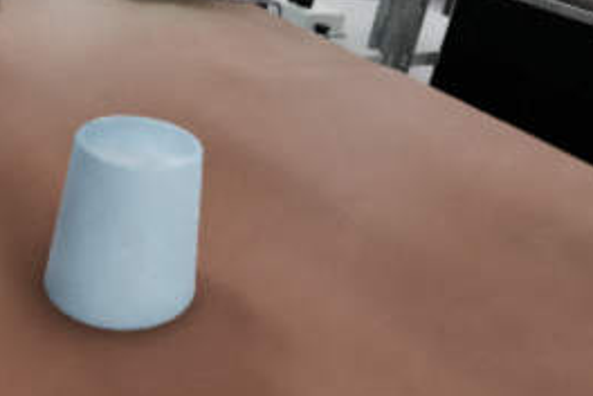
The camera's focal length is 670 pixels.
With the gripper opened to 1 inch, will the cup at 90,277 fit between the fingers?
No
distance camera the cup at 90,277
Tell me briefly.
Roughly 12.0 inches.
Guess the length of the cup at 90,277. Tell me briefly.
Around 4.0 inches, longest side.
